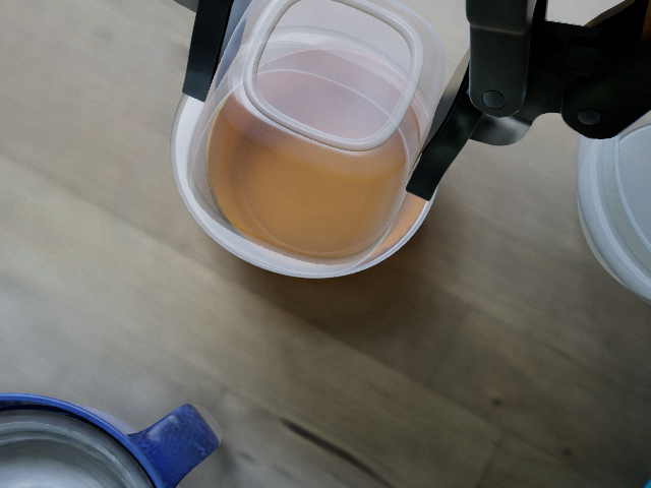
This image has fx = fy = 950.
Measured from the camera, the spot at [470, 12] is 7.0 inches away.
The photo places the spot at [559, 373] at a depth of 13.1 inches.
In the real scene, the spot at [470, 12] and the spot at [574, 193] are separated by 6.9 inches, point to point.
